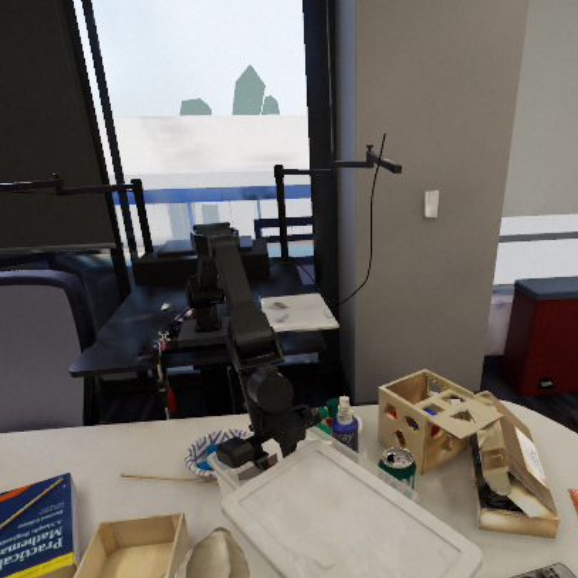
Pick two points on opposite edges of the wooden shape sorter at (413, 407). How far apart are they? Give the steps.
Actual span: about 22.8 cm
Edge pixels: (382, 384), (467, 448)
Apparent span = sqrt((467 - 382)^2 + (448 - 384)^2) = 106 px
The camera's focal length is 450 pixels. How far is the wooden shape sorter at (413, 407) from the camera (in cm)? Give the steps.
Depth = focal length * actual span / apparent span = 450 * 22.8 / 106 = 96.8 cm
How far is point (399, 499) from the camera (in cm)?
65.7
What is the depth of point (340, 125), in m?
2.208
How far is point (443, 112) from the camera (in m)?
1.872
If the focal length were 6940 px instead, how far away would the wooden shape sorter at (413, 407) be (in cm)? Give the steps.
Depth = focal length * actual span / apparent span = 6940 * 22.8 / 106 = 1492.8 cm
